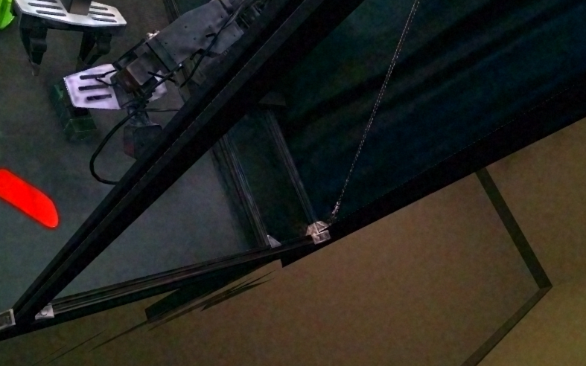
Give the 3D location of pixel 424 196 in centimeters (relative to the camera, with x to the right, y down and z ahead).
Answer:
(24.3, 2.4, 80.5)

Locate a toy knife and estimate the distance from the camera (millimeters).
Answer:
[3, 179], 592 millimeters

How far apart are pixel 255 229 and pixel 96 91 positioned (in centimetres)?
40.8

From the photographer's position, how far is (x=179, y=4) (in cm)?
103.1

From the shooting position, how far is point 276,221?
3.008ft

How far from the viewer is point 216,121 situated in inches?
8.51

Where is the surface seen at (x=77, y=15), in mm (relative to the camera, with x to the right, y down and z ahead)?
(-306, -239, 588)

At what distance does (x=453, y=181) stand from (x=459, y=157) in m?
0.058

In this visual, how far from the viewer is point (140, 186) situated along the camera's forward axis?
26.6 centimetres

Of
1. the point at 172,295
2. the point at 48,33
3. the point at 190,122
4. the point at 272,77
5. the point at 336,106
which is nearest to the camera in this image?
the point at 272,77

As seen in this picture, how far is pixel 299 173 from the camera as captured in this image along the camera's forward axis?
1.010 meters

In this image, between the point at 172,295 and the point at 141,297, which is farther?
the point at 172,295

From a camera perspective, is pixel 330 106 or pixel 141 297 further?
pixel 330 106

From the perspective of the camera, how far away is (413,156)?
808mm

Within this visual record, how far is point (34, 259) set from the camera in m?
0.578

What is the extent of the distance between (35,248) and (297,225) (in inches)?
20.51

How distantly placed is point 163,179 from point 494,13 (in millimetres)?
638

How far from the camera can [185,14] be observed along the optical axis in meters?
0.515
